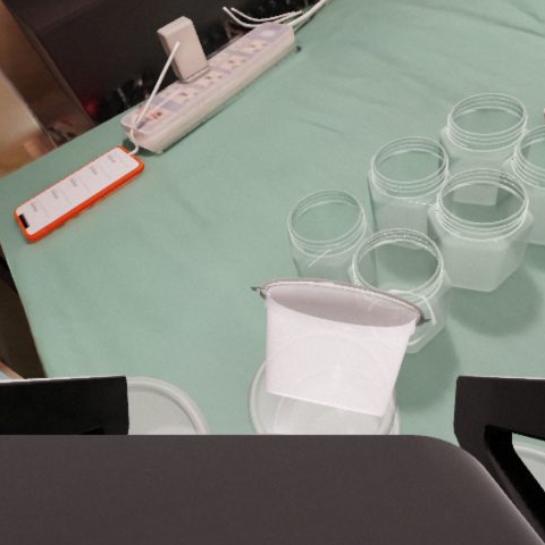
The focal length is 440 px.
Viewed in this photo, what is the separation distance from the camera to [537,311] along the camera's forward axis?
0.30 meters

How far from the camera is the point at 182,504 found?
0.074ft

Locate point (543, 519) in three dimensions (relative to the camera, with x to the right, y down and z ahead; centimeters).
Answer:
(4.8, 4.3, 7.8)

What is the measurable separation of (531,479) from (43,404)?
0.09 meters

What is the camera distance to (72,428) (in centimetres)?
7.7

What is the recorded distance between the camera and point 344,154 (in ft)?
1.46

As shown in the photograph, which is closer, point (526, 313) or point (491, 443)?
point (491, 443)

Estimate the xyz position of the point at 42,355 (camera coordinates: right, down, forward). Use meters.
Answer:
(-0.201, 0.073, 0.385)

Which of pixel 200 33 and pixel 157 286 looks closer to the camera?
pixel 157 286

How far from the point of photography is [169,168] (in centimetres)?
50.6

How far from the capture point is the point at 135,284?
0.41 m

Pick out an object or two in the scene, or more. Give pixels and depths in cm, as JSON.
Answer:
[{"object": "white power strip", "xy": [168, 124], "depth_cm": 51.9}, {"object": "clear jar", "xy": [475, 214], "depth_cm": 33.3}, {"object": "phone", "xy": [40, 207], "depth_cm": 51.1}, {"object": "white plastic container", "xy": [345, 348], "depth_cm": 16.4}]

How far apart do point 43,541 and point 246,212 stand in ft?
1.36

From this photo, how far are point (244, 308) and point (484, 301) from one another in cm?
17.9

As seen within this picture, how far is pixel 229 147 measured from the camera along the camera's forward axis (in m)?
0.50

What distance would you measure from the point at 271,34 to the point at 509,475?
608mm

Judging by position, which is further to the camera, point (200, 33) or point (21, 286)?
point (200, 33)

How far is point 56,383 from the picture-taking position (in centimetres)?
7.2
